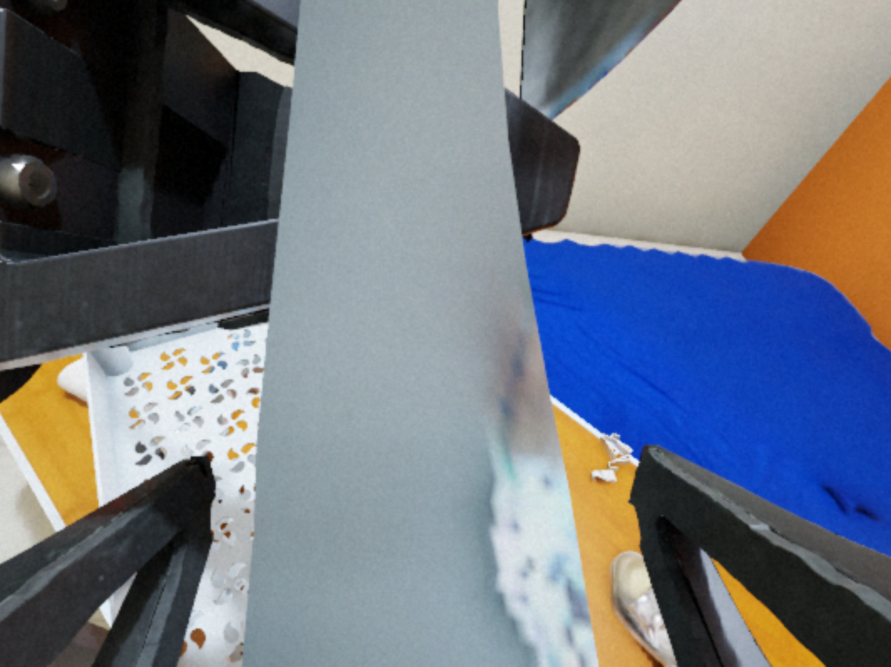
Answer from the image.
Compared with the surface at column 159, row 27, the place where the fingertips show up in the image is lower.
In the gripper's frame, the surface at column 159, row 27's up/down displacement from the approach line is 7.9 cm up.
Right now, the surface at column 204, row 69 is 10.4 cm from the gripper tips.
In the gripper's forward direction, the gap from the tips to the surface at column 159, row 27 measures 0.5 cm.
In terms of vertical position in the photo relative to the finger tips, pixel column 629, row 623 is further down.
